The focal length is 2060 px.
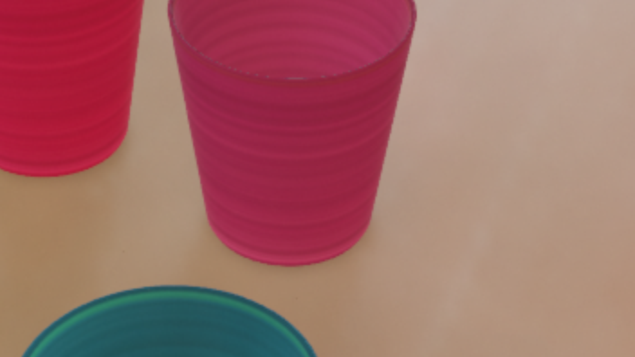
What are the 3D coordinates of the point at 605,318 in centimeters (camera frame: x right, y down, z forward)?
(9.1, 4.4, 64.6)

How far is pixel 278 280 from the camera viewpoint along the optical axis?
65.7 centimetres

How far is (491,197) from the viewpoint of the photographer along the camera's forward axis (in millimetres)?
692

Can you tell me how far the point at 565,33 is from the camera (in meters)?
0.770

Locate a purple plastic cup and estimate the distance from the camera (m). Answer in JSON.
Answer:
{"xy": [293, 18], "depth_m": 0.672}

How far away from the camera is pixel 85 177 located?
69.6 cm

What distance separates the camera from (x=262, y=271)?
0.660 m

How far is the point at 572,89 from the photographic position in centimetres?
74.2

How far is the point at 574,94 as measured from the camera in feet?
2.426

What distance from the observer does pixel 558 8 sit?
783mm

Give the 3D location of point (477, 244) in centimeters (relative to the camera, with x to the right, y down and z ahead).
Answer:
(5.2, 2.1, 67.3)

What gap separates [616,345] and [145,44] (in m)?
0.221
